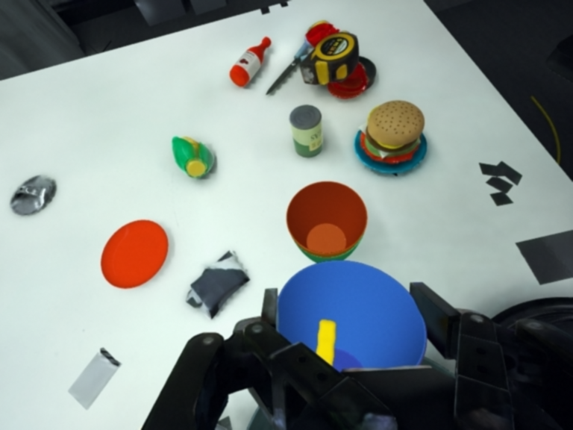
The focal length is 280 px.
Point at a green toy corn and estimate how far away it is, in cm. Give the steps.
Location: (193, 154)
Edge pixels: (173, 137), (207, 171)
Span in the image = sqrt((207 - 173)^2 + (171 - 137)^2) = 48 px
Physical span: about 6.9 cm
Distance = focal length * physical span / span in the image = 280 * 6.9 / 48 = 40.2 cm
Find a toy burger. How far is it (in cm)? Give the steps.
Location: (389, 129)
Edge pixels: (383, 161), (396, 100)
Span in the image = sqrt((396 - 383)^2 + (161 - 100)^2) = 62 px
Physical span: about 7.8 cm
Distance = focal length * physical span / span in the image = 280 * 7.8 / 62 = 35.2 cm
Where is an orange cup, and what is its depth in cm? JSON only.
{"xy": [339, 213], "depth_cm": 32.4}
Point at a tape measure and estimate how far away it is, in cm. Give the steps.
Location: (321, 63)
Edge pixels: (300, 62), (358, 54)
Span in the image = sqrt((358 - 300)^2 + (62 - 54)^2) = 59 px
Physical span: about 8.8 cm
Distance = focal length * physical span / span in the image = 280 * 8.8 / 59 = 41.8 cm
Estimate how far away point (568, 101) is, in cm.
129.4
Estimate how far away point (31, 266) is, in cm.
39.7
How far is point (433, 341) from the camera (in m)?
0.133
